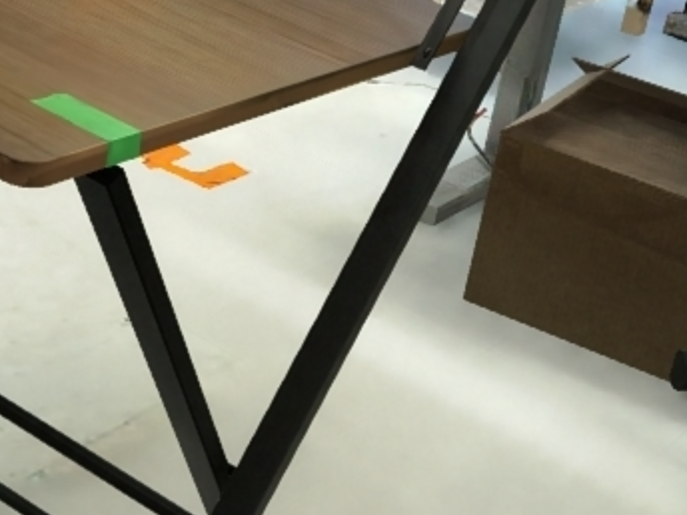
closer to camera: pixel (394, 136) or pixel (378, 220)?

Pixel (378, 220).

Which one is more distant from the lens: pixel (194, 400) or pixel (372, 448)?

Pixel (372, 448).

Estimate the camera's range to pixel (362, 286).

Around 1.04 meters.

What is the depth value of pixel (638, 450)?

Around 1.89 meters.

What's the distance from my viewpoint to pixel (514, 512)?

Around 1.73 meters.

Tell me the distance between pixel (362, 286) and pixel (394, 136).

Around 1.68 meters.

